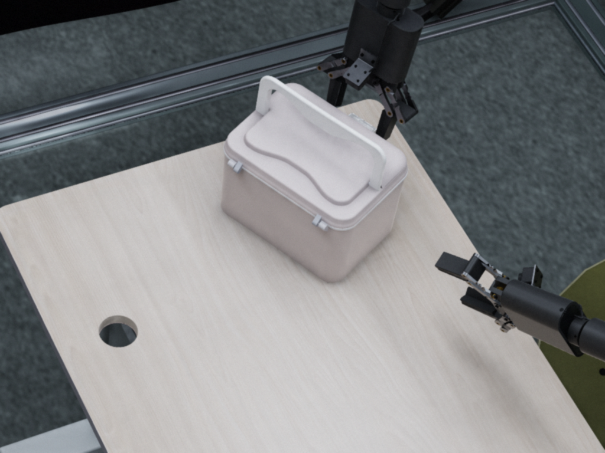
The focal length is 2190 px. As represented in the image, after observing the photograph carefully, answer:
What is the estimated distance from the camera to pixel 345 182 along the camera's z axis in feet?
9.450

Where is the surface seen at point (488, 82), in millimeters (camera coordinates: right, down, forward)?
(346, -269, 4084)

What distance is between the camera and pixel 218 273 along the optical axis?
2.956 meters

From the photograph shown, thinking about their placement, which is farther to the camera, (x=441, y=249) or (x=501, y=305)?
(x=441, y=249)

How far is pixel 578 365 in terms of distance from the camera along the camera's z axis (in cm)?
325.9

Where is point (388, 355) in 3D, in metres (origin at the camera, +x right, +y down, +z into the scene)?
(0.114, 0.172, 2.902)

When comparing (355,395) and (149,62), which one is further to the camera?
(149,62)

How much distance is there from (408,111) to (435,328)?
29.3 centimetres

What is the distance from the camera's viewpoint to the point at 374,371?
2884 millimetres

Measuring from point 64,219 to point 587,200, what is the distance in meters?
1.262

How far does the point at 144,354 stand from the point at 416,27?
55.4cm

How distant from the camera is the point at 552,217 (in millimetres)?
3897

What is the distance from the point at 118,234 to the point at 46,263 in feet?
0.361

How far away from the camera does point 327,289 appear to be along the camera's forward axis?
2959 millimetres

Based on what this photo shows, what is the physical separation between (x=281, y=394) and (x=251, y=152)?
32.5 cm

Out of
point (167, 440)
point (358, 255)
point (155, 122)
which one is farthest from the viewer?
point (155, 122)

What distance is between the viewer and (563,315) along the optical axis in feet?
8.881

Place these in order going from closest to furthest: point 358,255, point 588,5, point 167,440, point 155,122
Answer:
1. point 167,440
2. point 358,255
3. point 155,122
4. point 588,5

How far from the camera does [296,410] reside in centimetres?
283.3

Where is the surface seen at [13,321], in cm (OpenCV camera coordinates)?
(-47.9, 15.8, 363.2)

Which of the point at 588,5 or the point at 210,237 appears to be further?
the point at 588,5

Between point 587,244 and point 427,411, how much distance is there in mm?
1090

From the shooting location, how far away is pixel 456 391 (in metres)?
2.878
